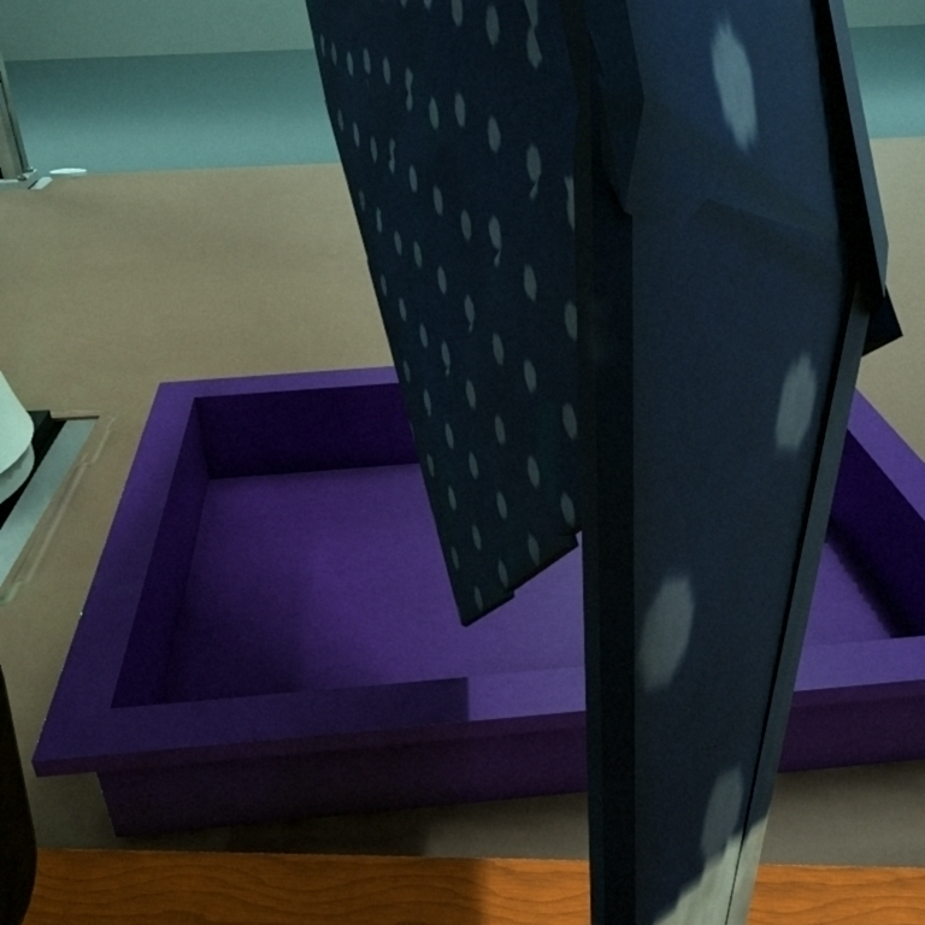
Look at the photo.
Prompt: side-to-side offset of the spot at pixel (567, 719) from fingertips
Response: Right: 3.3 cm

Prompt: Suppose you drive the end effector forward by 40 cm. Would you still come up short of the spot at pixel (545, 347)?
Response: No

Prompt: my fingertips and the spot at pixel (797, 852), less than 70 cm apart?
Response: Yes

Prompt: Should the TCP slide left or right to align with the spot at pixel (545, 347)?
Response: Right

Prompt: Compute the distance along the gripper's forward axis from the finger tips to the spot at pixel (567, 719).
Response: 23.6 cm

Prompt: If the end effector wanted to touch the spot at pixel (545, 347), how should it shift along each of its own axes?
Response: Right: 1.6 cm, down: 2.4 cm, forward: 18.0 cm

